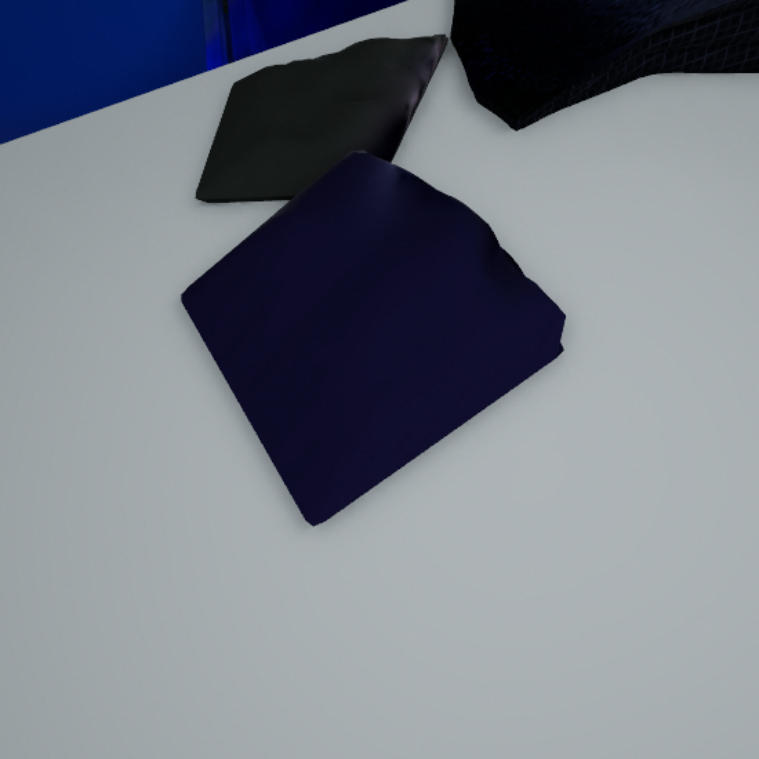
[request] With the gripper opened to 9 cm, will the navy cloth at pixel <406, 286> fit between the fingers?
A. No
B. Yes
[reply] A
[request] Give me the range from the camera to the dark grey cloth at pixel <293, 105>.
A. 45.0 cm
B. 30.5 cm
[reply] A
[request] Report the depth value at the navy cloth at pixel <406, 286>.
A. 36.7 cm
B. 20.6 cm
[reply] A
